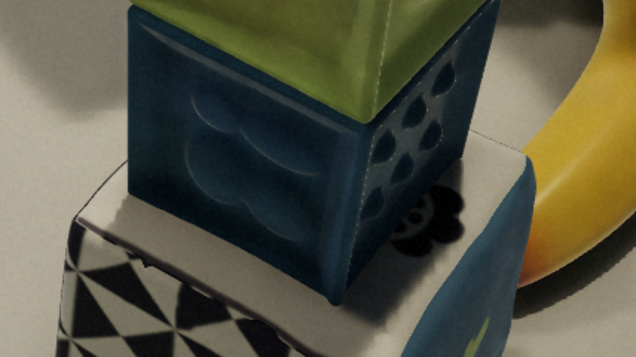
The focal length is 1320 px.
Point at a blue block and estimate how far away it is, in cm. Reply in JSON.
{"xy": [352, 182], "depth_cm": 23.7}
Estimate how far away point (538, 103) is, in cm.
42.1
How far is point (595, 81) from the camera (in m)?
0.381
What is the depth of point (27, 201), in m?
0.389
